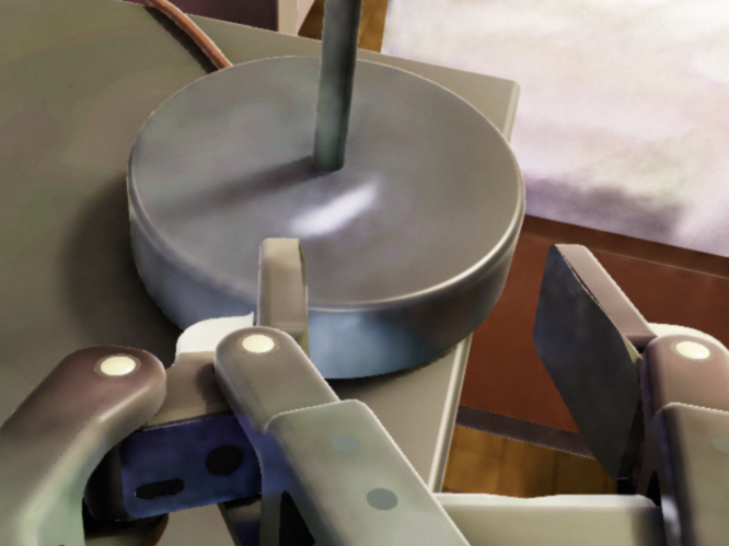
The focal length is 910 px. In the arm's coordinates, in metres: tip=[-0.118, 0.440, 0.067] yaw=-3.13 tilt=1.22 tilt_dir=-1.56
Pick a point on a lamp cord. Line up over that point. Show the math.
Lamp cord: pixel (203, 44)
Spot straight below the gripper: (373, 488)
Offset right in the picture ≈ -0.052 m
Offset up in the picture ≈ 0.194 m
Picture right, in the arm's axes = (cos(yaw), sin(yaw)) = (cos(-3.13), sin(-3.13)) = (-1.000, -0.012)
Picture up, in the arm's axes = (-sin(yaw), cos(yaw)) = (0.012, -1.000)
Move = offset right × picture right + offset up × picture up = -0.052 × (-1.000, -0.012) + 0.194 × (0.012, -1.000) = (0.054, -0.193) m
New position = tip + move = (-0.118, 0.440) + (0.054, -0.193) = (-0.064, 0.247) m
Distance to move = √(0.054² + (-0.193)²) = 0.200 m
Already lined up (within 0.02 m)? 0.200 ≥ 0.02, so no
